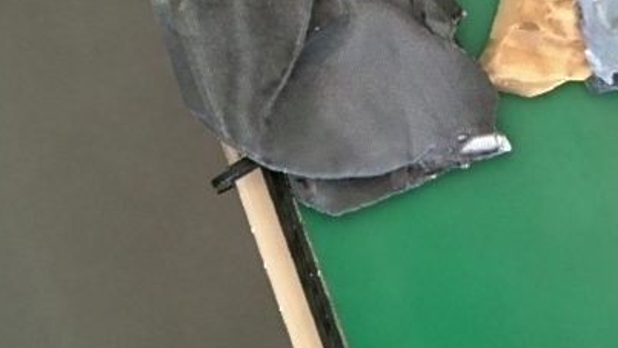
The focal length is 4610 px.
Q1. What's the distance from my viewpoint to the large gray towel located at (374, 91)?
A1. 14.6 feet

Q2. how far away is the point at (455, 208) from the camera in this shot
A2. 14.7 feet

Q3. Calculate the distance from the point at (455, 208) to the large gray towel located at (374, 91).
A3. 0.5 feet

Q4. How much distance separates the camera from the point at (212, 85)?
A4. 14.6 feet

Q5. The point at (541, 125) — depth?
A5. 14.7 feet

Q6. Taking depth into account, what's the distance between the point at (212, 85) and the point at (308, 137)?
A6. 0.3 feet

